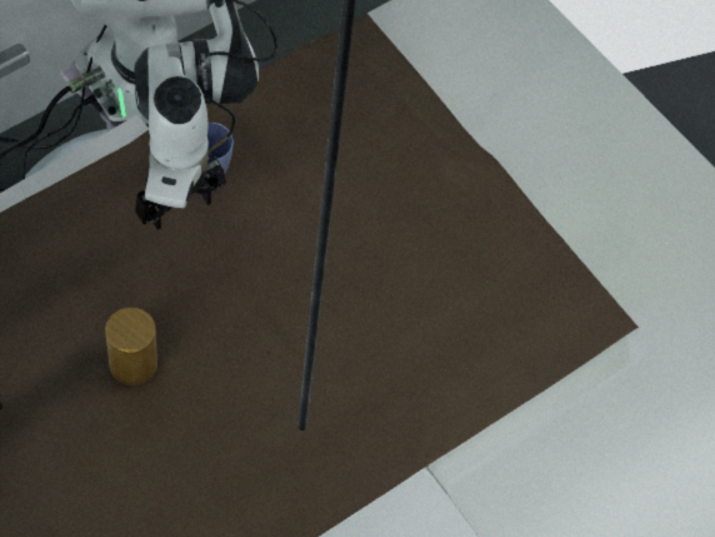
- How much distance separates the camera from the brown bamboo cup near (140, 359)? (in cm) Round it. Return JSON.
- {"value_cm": 296}
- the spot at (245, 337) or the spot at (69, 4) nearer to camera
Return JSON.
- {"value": "spot at (245, 337)"}
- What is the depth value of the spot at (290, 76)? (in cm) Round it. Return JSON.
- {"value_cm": 335}
